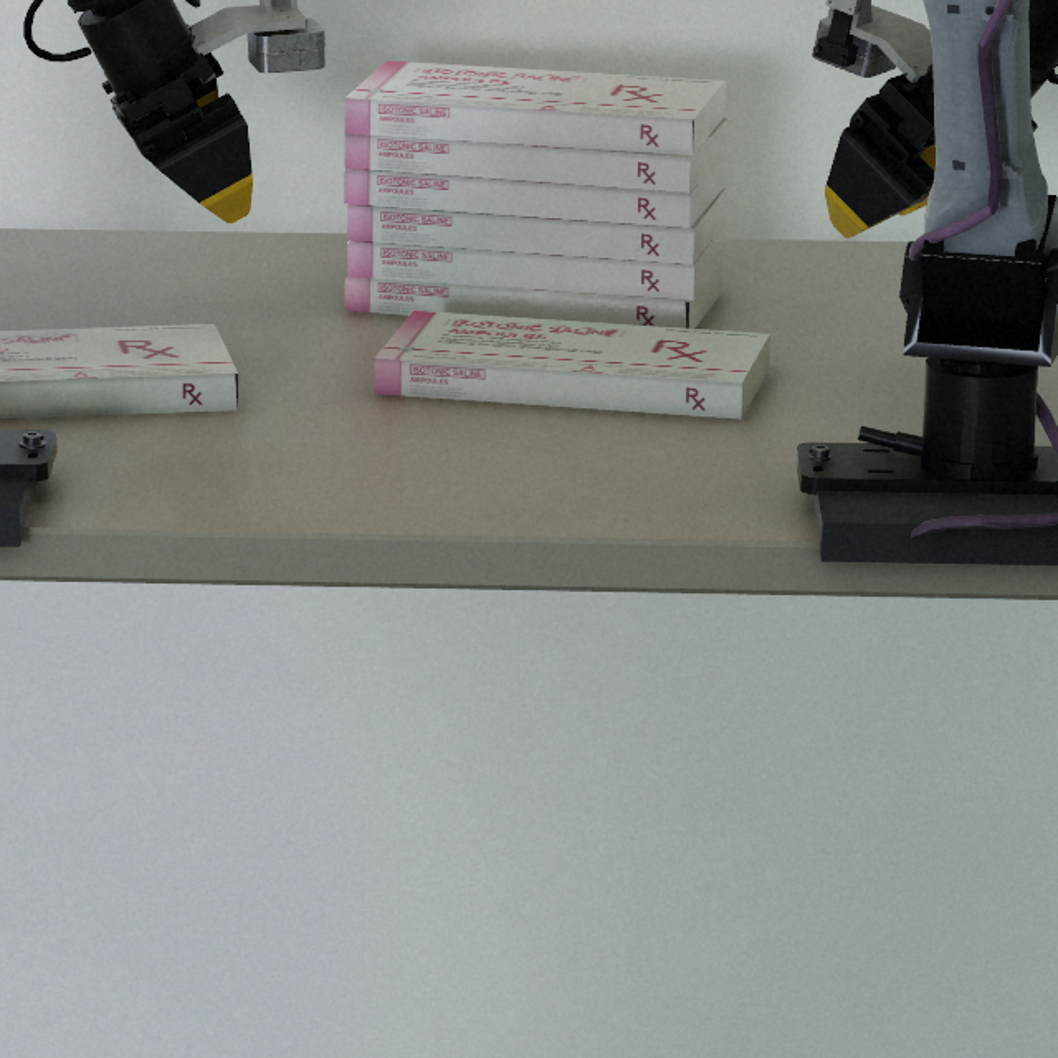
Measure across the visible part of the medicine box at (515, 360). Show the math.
Physical size ≈ 23.1 cm
Edges: (380, 351), (765, 377)
Size in pixels = √((765 - 380)² + (377 - 351)²) = 386 px
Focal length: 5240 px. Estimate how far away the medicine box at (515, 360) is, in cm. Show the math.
Distance from the camera = focal length · physical size / size in pixels = 5240 · 23.1 / 386 = 313.6 cm
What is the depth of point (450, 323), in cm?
322.4
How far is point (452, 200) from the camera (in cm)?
330.1
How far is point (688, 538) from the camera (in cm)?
288.7
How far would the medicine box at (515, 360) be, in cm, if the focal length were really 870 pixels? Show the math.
Distance from the camera = focal length · physical size / size in pixels = 870 · 23.1 / 386 = 52.1 cm
